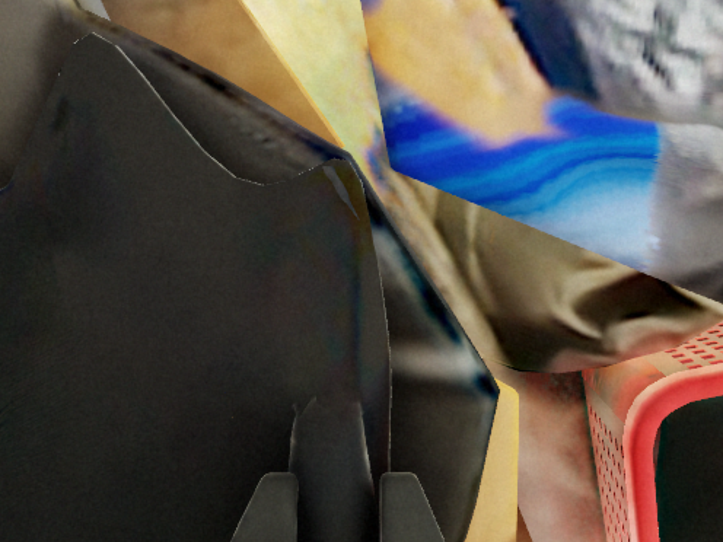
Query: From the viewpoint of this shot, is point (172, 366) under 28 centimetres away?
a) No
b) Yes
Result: b) Yes
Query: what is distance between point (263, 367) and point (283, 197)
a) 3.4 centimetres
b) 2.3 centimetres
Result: b) 2.3 centimetres
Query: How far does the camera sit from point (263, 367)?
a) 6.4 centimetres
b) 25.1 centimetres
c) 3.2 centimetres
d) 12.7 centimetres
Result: d) 12.7 centimetres
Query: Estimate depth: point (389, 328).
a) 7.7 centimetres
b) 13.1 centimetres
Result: b) 13.1 centimetres
